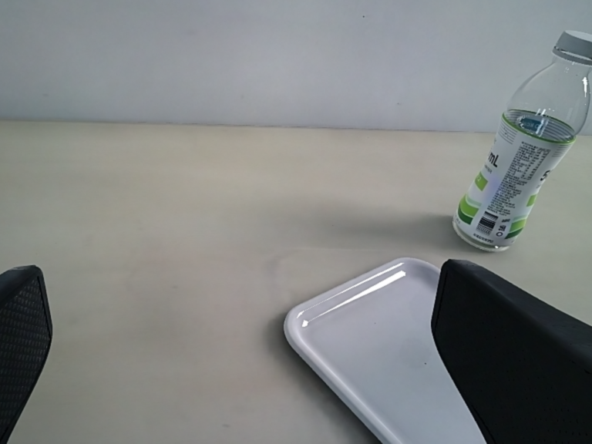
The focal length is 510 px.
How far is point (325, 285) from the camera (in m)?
0.473
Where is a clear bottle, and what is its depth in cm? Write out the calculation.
Position in the image: (511, 197)
Edge pixels: (469, 243), (580, 55)
Size in the image = √((580 - 469)² + (243 - 55)²) = 218 px
True size ≈ 20.8 cm
Distance = focal length × true size / size in the image = 510 × 20.8 / 218 = 48.7 cm
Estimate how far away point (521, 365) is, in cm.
9.3
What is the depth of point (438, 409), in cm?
37.5
